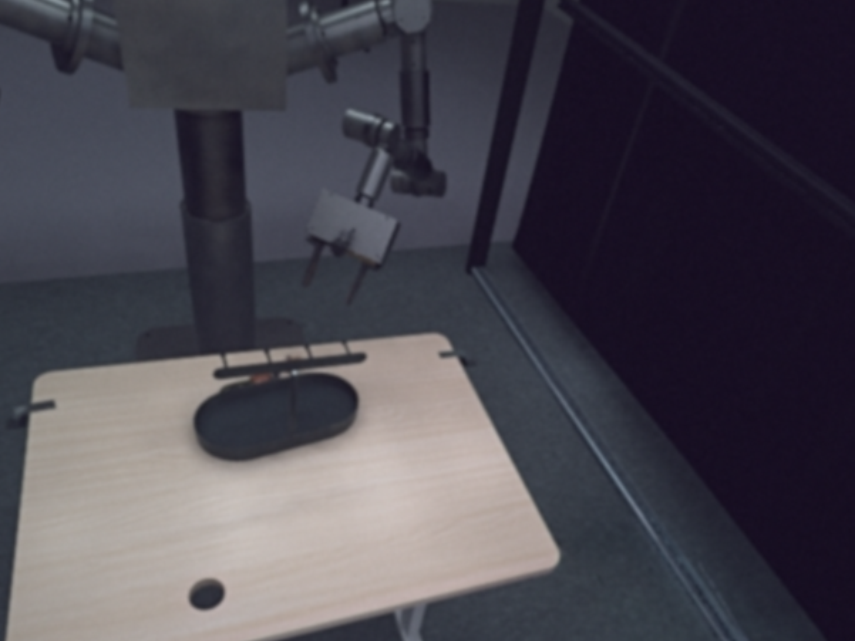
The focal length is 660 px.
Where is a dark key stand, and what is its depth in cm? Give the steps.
Position in the image: (278, 422)
Endpoints: (195, 410), (358, 395)
Span in the image = sqrt((358 - 195)^2 + (410 - 395)^2) = 164 px
Physical span: about 29.6 cm
Depth = focal length * physical span / span in the image = 660 * 29.6 / 164 = 119.1 cm
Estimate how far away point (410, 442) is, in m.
1.233
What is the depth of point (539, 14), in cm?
232.6
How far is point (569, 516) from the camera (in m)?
2.104
